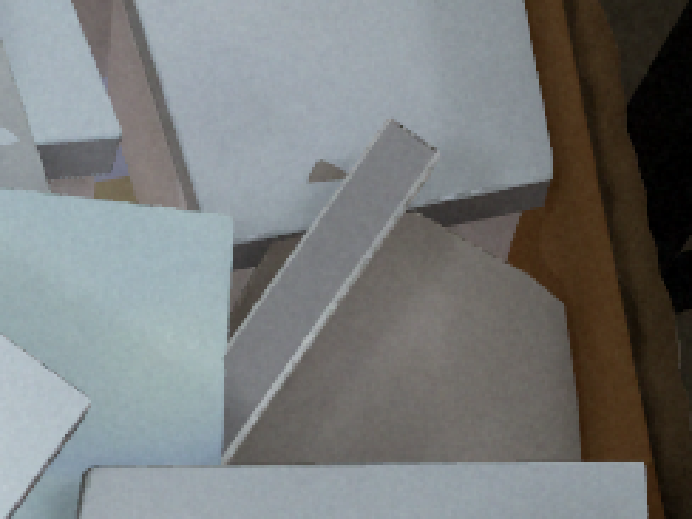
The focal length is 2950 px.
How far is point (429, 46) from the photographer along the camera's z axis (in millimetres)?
769

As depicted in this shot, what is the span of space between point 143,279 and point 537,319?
0.107 m

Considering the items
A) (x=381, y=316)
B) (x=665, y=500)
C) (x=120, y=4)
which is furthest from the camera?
(x=120, y=4)

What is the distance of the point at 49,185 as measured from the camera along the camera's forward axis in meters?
0.730

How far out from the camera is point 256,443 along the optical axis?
0.729 m

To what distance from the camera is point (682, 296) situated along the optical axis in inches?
45.42

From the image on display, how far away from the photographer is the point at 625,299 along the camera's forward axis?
0.728 metres

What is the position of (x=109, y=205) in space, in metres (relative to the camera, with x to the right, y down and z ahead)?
(-0.056, -0.013, 0.703)

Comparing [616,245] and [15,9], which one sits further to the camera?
[15,9]

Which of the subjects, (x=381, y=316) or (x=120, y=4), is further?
(x=120, y=4)

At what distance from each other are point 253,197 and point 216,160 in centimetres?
1.4

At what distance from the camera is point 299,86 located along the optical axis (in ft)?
2.489

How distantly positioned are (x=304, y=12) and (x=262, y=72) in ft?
0.073

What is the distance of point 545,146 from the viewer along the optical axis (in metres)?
0.758

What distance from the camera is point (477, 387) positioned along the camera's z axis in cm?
74.1

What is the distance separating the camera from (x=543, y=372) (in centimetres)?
74.4

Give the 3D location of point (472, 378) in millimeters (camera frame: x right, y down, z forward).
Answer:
(32, 30, 741)

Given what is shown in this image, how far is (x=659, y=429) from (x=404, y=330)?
0.082 m

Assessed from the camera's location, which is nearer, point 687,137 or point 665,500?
point 665,500

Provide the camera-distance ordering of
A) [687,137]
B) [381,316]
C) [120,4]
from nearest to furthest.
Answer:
[381,316]
[120,4]
[687,137]

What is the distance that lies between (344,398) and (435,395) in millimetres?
23

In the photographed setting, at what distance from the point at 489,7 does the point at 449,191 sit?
59 millimetres

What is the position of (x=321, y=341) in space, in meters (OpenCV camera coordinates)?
(-0.006, 0.021, 0.737)
